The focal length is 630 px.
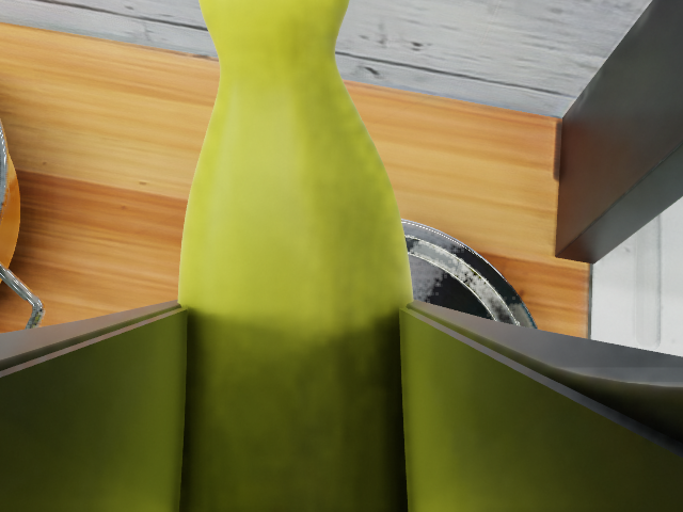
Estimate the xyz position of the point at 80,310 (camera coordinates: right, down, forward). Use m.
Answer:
(-0.073, 0.015, 0.173)

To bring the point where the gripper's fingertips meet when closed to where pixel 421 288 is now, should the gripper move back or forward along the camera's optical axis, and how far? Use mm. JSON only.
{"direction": "forward", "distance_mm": 82}

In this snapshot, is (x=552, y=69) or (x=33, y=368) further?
(x=552, y=69)

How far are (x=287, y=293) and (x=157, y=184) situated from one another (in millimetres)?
129

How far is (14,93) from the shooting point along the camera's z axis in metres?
0.19

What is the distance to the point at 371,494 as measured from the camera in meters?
0.07

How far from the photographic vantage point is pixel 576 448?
0.098 ft

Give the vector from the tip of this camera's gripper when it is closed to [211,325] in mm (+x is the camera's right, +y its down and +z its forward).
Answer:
(-8, -2, -25)

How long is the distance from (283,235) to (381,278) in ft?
0.04

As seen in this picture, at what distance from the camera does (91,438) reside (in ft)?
0.15

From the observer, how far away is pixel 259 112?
0.07 m

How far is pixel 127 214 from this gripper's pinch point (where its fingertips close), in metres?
0.10

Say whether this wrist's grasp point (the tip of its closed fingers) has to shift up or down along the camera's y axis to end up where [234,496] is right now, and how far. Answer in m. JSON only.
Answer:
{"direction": "down", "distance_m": 0.017}

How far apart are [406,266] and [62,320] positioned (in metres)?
0.13

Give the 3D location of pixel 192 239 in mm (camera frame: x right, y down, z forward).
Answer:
(-18, -2, 73)

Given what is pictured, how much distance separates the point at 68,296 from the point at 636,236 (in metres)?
0.17

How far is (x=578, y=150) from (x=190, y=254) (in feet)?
0.47

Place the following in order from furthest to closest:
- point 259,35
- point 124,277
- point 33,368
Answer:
point 124,277 > point 259,35 > point 33,368

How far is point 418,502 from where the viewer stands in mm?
70

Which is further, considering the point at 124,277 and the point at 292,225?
the point at 124,277

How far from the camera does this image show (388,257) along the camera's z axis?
76 mm

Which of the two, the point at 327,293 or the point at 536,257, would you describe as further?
the point at 536,257

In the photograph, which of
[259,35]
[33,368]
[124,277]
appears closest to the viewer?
[33,368]

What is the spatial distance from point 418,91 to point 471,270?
0.06 metres

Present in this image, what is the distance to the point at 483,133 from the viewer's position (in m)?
0.20

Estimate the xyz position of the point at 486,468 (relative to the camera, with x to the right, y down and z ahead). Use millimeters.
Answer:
(10, 15, 44)

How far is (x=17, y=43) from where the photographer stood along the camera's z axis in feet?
0.65
